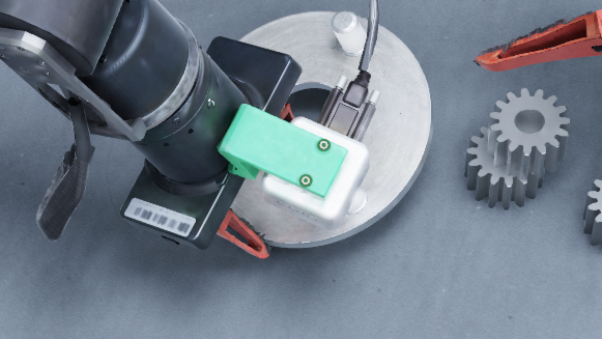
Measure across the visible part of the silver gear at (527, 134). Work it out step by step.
Actual size ~ 4.4 cm
Edges: (523, 180), (532, 96)
Apparent size = sqrt((532 - 523)**2 + (180 - 96)**2) = 84 px
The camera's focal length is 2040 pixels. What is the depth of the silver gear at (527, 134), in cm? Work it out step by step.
Depth = focal length * actual size / apparent size = 2040 * 4.4 / 84 = 106.9 cm
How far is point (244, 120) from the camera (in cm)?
98.5
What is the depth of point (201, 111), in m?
0.97
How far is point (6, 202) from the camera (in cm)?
115.0
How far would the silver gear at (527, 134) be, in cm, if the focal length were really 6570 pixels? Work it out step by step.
Depth = focal length * actual size / apparent size = 6570 * 4.4 / 84 = 344.1 cm
